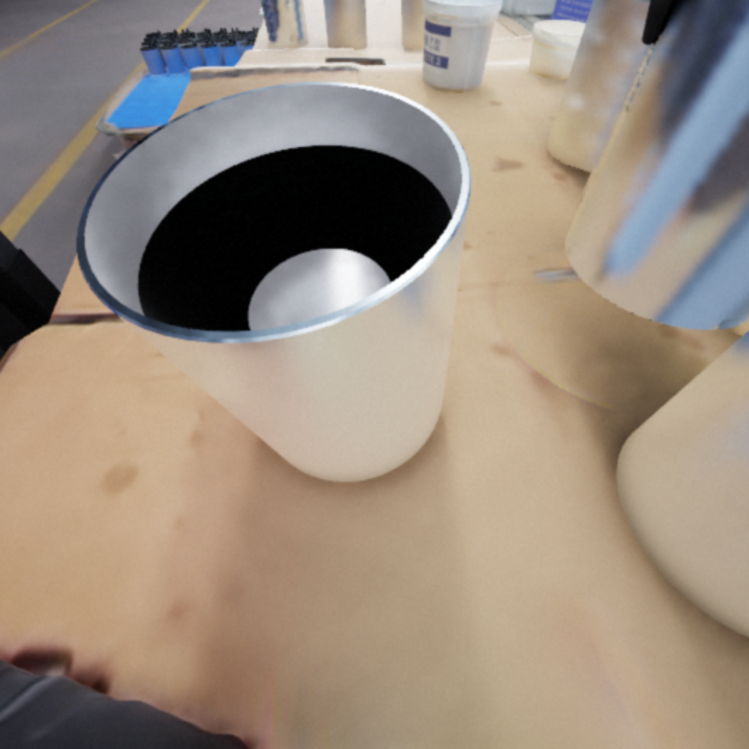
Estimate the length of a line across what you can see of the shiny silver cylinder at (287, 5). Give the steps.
Real size: about 8.2 cm
Edge pixels: (262, 10), (303, 2)
Apparent size = sqrt((303 - 262)^2 + (10 - 2)^2) = 42 px
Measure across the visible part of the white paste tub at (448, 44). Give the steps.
Real size: about 7.2 cm
Edge pixels: (423, 40), (490, 40)
Apparent size = 490 - 423 = 67 px
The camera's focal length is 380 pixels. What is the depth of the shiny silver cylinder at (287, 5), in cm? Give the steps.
Distance = focal length * real size / apparent size = 380 * 8.2 / 42 = 74.2 cm
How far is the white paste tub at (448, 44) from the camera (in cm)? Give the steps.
Distance = focal length * real size / apparent size = 380 * 7.2 / 67 = 40.8 cm
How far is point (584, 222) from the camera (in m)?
0.16
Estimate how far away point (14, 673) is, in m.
0.11
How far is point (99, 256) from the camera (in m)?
0.08
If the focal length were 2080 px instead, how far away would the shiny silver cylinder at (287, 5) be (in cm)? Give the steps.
Distance = focal length * real size / apparent size = 2080 * 8.2 / 42 = 406.1 cm
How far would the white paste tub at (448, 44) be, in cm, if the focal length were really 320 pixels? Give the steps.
Distance = focal length * real size / apparent size = 320 * 7.2 / 67 = 34.4 cm
